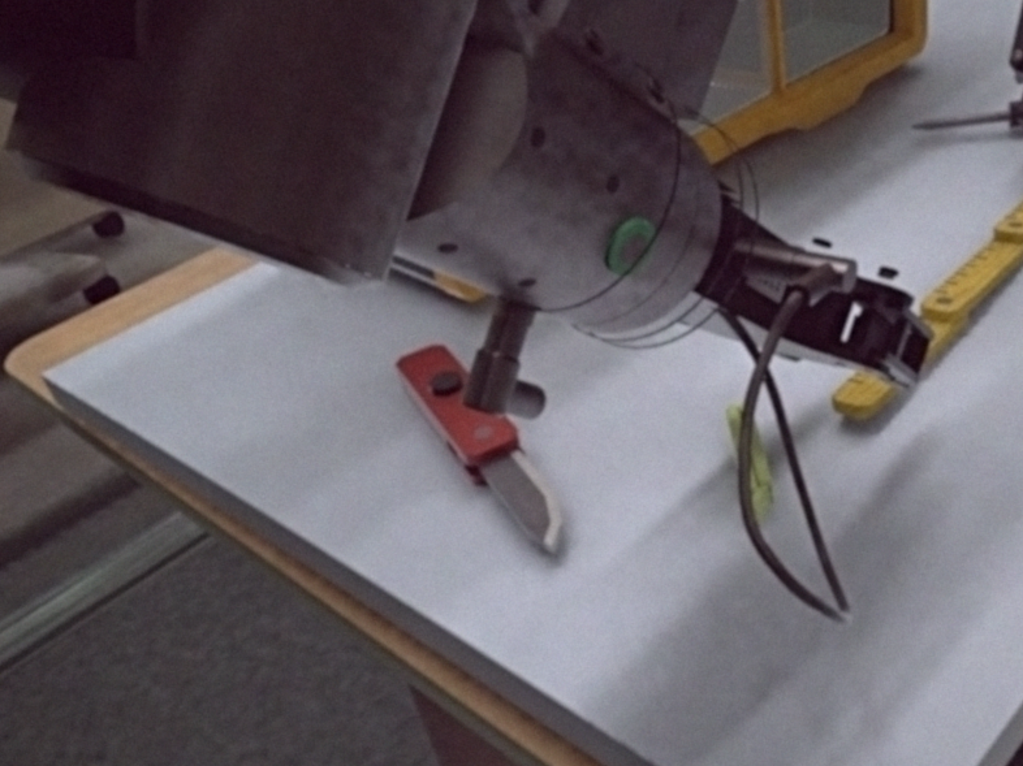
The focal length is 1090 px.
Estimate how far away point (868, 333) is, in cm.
34.1
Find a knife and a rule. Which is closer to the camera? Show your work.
Knife: pixel (500, 468), depth ≈ 41.7 cm
Rule: pixel (989, 272), depth ≈ 47.8 cm
Depths: 41.7 < 47.8
Answer: knife
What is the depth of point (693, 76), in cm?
26.1
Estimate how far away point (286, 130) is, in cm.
15.5
